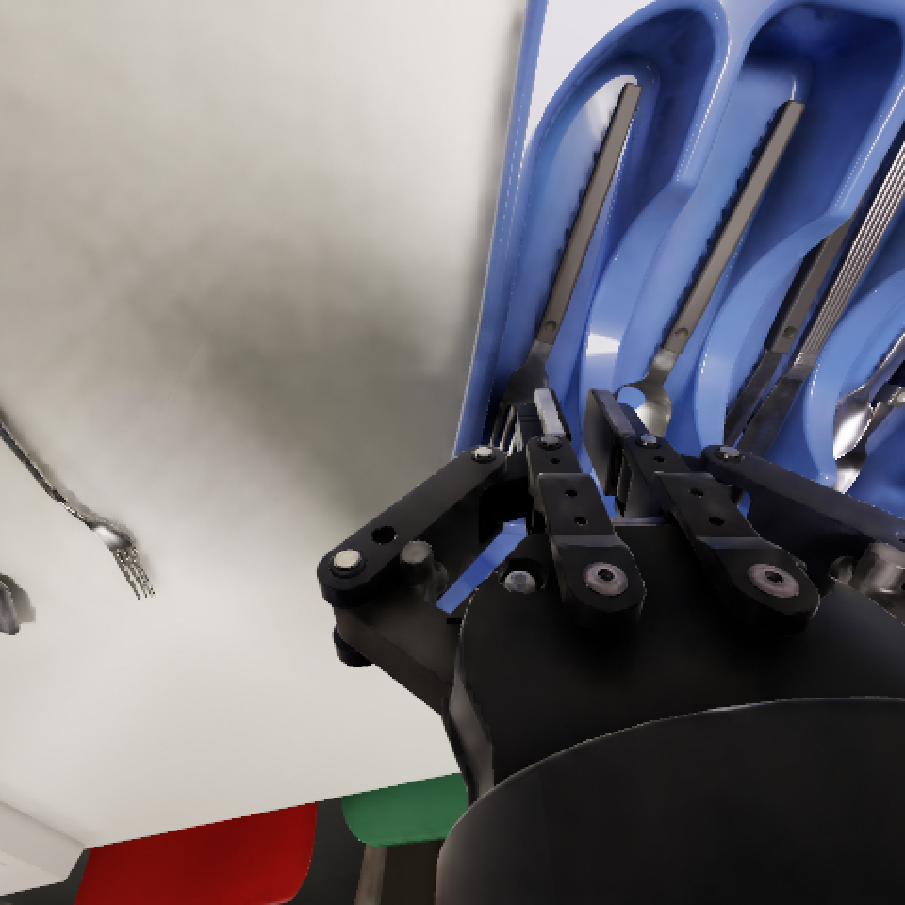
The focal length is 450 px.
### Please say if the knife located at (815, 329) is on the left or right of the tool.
right

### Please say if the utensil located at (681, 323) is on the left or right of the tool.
right

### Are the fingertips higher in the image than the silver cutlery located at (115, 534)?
yes

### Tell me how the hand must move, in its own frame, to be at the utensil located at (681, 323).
7.3 cm to the right, 1.0 cm up, 9.3 cm forward

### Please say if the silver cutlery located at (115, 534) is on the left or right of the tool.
left

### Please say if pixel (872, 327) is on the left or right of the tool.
right

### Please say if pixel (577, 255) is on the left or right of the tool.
right

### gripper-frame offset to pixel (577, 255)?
1.5 cm to the right, 4.3 cm up, 9.3 cm forward

